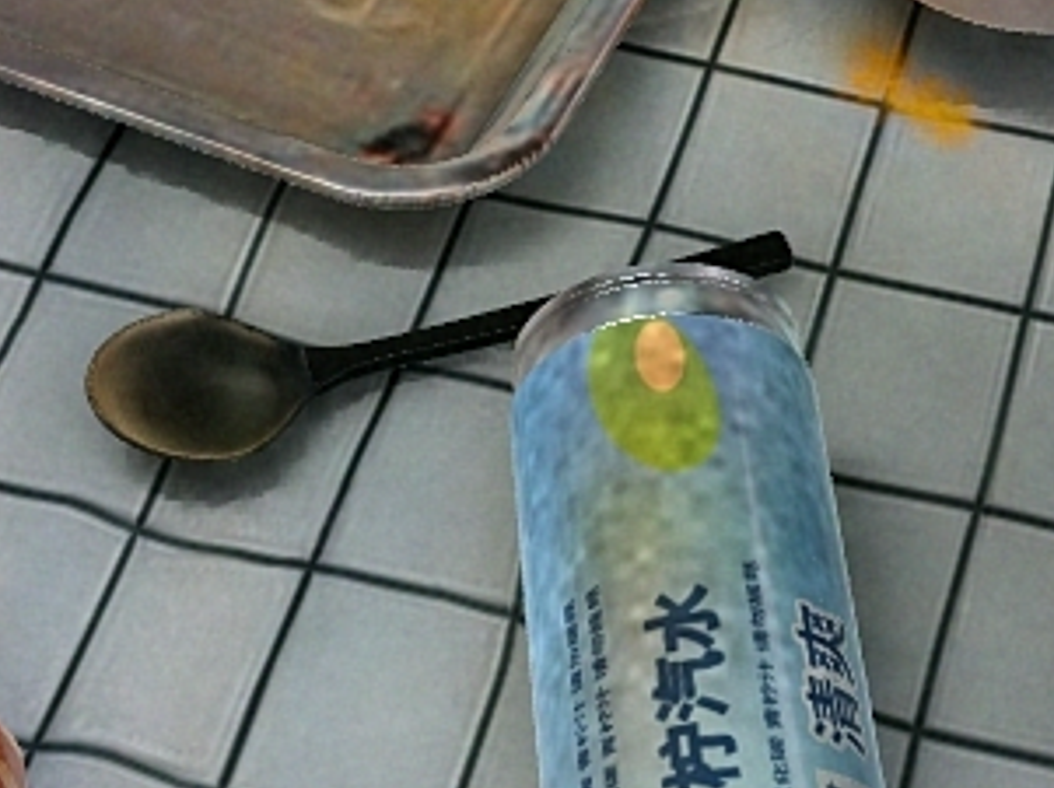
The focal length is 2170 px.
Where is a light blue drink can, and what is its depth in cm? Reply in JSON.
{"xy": [663, 372], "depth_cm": 34.7}
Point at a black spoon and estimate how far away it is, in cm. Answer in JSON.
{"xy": [155, 383], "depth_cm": 40.2}
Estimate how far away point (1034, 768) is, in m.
0.375
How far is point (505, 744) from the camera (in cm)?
37.4
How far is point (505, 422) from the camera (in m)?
0.407
